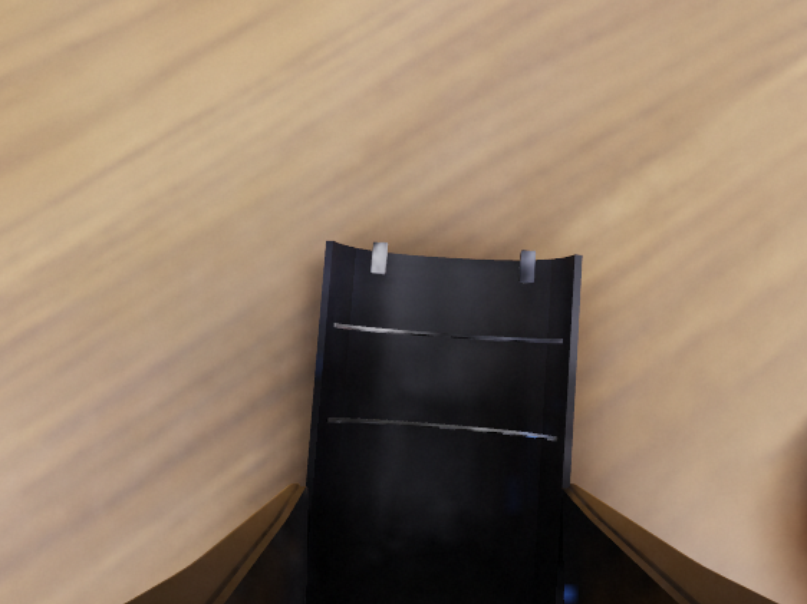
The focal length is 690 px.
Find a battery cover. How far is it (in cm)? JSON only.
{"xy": [474, 357], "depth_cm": 11.9}
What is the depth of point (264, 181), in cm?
15.4
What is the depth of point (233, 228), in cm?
15.0
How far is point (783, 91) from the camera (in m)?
0.16
